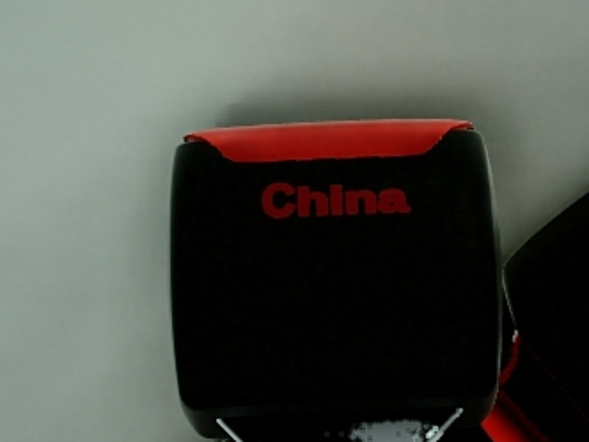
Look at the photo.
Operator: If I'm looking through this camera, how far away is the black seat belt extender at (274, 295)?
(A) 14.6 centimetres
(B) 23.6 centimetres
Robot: (A)
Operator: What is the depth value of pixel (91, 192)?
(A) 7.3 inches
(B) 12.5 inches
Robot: (A)
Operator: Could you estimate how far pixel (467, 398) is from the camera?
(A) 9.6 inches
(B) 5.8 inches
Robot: (B)
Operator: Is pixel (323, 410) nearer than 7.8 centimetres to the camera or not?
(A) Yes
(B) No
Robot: (B)
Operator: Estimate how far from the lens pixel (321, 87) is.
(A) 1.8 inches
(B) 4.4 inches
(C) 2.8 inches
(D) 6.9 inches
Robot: (D)
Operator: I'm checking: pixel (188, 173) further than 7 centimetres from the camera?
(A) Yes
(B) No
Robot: (A)
